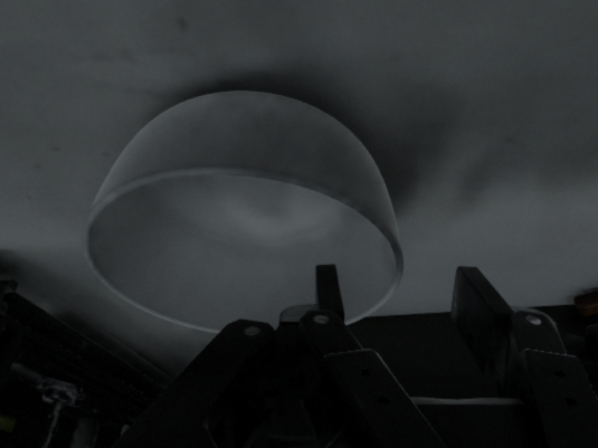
Q: I need to know: is the spot at pixel (268,388) over 9.4 inches from the camera?
A: No
Q: Identify whichever of the spot at pixel (291,51) and the spot at pixel (499,431) lies farther from the camera.
A: The spot at pixel (291,51)
Q: Please report the distance between the lens and the spot at pixel (541,131).
A: 6.8 inches
Q: What is the depth value of the spot at pixel (141,332)?
A: 13.6 inches
Q: Which sits in front relative to the camera, the spot at pixel (562,96) or the spot at pixel (440,286)?
A: The spot at pixel (562,96)
Q: What's the as-the-crow-flies distance from the spot at pixel (141,332) to the spot at pixel (541,131)?
A: 11.7 inches
